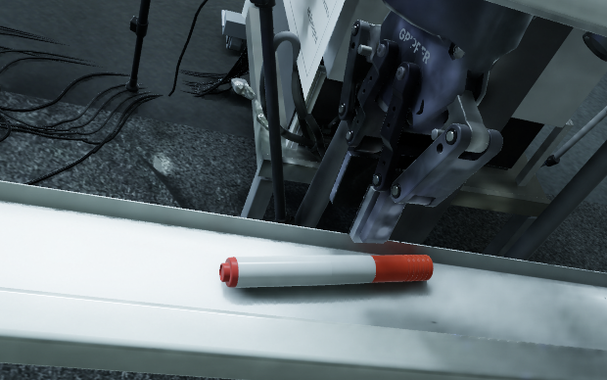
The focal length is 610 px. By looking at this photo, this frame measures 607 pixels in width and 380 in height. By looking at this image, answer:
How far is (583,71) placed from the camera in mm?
1001

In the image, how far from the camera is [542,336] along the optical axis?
396 millimetres

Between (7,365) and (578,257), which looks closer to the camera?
(7,365)

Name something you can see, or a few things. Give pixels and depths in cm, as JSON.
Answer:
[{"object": "white marker", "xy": [299, 271], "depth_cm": 35.1}]

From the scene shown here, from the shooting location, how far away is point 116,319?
0.28 m

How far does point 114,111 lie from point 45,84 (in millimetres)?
161

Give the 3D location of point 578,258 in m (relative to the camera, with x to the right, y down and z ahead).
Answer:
(0.708, 0.175, 1.543)

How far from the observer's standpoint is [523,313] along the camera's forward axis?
404 mm

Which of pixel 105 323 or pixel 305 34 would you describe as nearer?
pixel 105 323

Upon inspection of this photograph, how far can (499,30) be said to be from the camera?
10.69 inches

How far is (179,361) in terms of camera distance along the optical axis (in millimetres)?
292

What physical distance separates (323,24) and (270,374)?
0.54 m

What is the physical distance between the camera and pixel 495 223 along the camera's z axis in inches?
60.55

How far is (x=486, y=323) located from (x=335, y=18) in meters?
0.44

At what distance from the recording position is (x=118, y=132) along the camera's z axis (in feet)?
4.46

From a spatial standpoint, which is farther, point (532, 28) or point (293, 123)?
point (293, 123)

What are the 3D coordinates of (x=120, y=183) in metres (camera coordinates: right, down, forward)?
(-0.369, -0.012, 1.262)

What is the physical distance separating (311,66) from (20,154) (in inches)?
28.90
